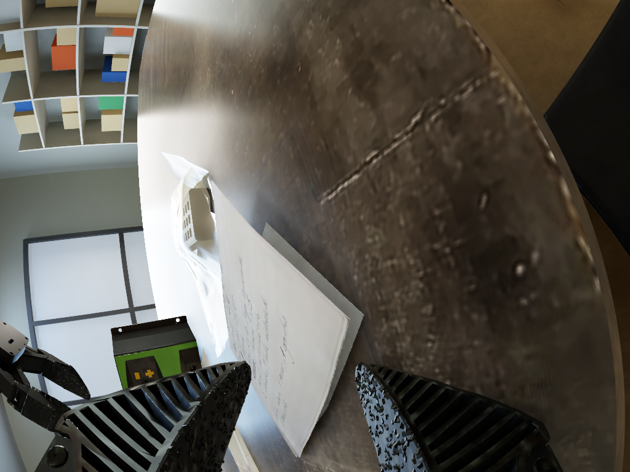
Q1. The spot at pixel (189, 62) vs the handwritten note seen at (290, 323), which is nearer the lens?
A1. handwritten note seen at (290, 323)

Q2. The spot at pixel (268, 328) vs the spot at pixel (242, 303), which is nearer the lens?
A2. spot at pixel (268, 328)

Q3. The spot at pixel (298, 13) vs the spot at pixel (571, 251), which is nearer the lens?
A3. spot at pixel (571, 251)

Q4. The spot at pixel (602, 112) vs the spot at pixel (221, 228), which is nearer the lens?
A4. spot at pixel (221, 228)

